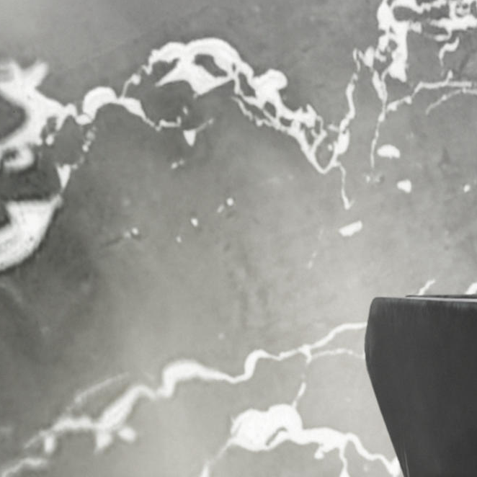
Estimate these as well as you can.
Query: how much further does the gripper need to advance to be level with the point at column 208, row 192
Report lengths in centimeters.
Result: 8.8 cm
Query: The point at column 226, row 331 is to the right of the end effector, true? Yes or no?
Result: Yes
Query: Figure out whether the point at column 208, row 192 lies left or right of the hand.
Result: Right
